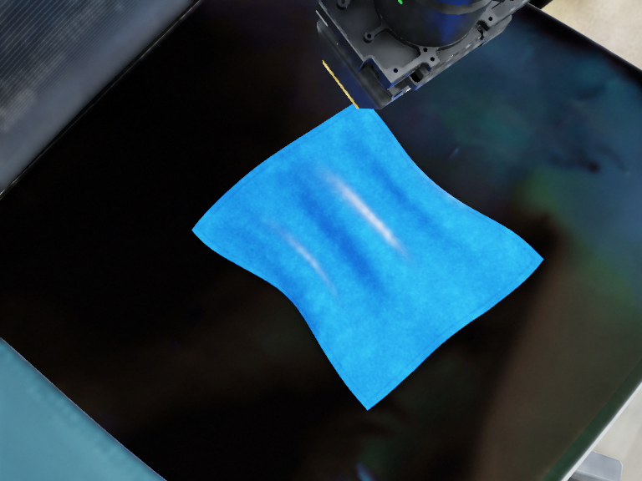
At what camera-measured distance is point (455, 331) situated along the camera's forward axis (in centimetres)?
84.7

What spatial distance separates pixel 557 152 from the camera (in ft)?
2.97

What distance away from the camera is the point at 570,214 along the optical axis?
34.83 inches

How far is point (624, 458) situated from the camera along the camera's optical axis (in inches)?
54.36

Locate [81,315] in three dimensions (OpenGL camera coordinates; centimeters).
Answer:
(-17.2, -5.4, -86.7)

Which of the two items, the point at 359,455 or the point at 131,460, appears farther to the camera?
the point at 359,455

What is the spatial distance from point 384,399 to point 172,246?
19.6cm

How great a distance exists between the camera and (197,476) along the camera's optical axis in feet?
2.65

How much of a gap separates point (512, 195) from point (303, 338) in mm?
189

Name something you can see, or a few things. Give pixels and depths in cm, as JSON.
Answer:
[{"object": "blue cloth", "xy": [381, 286], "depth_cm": 86.4}]

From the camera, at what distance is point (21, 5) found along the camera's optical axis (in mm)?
770

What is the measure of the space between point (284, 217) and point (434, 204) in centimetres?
11.1

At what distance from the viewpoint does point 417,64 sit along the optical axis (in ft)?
2.05

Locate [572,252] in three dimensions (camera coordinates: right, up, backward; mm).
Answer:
(182, -9, -872)

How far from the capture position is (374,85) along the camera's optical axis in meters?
0.66

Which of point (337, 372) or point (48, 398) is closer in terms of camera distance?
point (48, 398)

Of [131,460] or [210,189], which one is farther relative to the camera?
[210,189]

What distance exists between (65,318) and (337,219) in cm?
20.9
